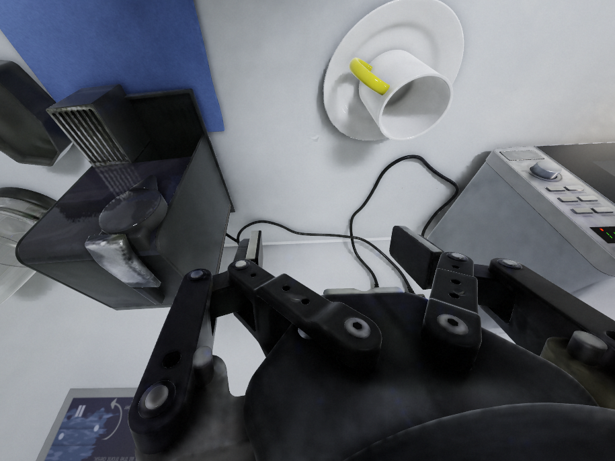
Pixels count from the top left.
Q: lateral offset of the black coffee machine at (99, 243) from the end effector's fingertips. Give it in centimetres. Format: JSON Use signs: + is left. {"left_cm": 20.4}
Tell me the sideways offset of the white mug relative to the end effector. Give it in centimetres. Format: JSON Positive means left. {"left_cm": -10.4}
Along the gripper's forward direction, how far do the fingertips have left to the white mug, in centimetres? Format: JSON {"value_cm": 13.4}
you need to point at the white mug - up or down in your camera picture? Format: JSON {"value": "up"}
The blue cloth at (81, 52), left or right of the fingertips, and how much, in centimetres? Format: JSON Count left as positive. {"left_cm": 29.5}
